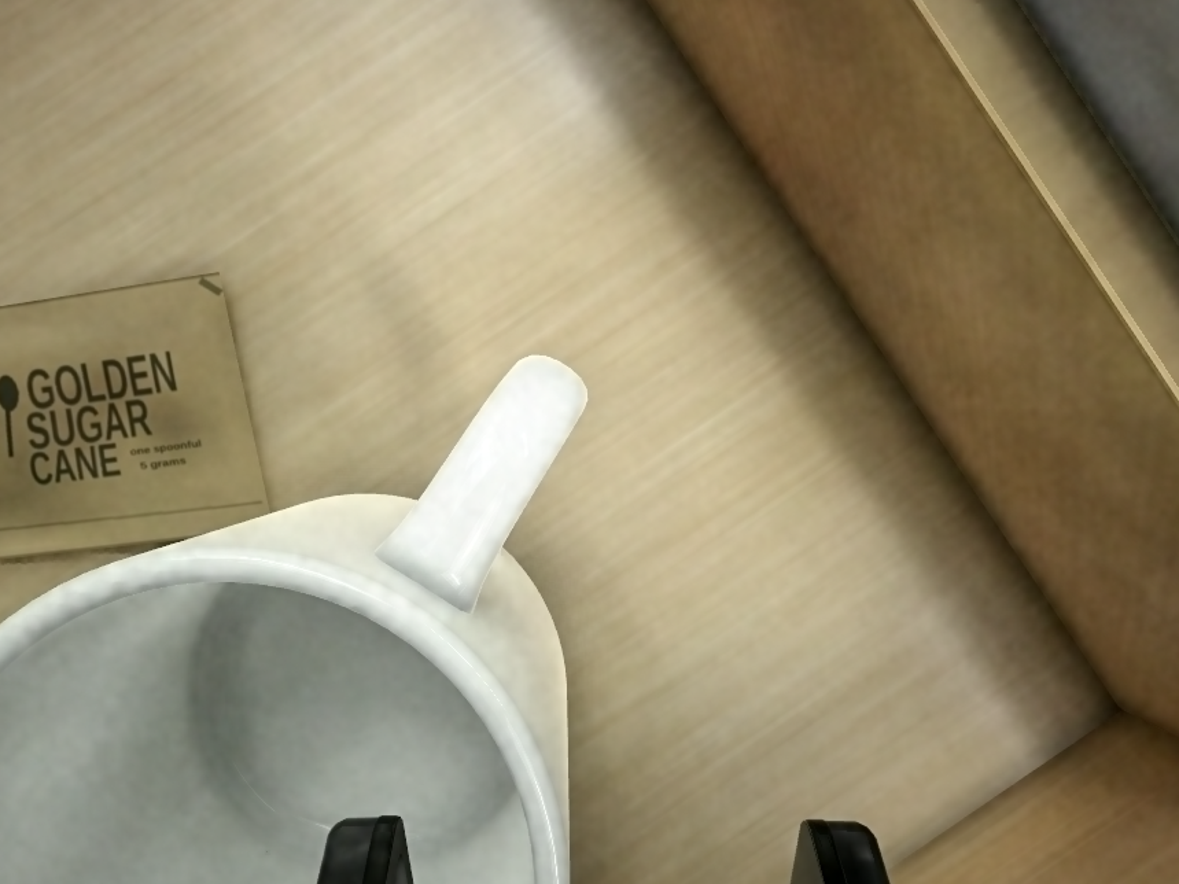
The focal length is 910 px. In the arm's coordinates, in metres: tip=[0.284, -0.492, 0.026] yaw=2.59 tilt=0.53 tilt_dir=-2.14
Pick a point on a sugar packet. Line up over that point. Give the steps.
Sugar packet: pixel (59, 453)
Spot straight below the gripper: (582, 643)
Error right in the picture: about -0.108 m
Error up in the picture: about 0.040 m
Picture right, in the arm's axes = (cos(yaw), sin(yaw)) = (cos(2.59), sin(2.59)) = (-0.852, 0.524)
Picture up, in the arm's axes = (-sin(yaw), cos(yaw)) = (-0.524, -0.852)
Move = error right * picture right + error up * picture up = -0.108 * (-0.852, 0.524) + 0.040 * (-0.524, -0.852) = (0.071, -0.091) m
New position = tip + move = (0.284, -0.492) + (0.071, -0.091) = (0.355, -0.583) m
Distance to move = sqrt(0.071^2 + (-0.091)^2) = 0.115 m
Lined up already (within 0.02 m)? 0.115 >= 0.02, so no
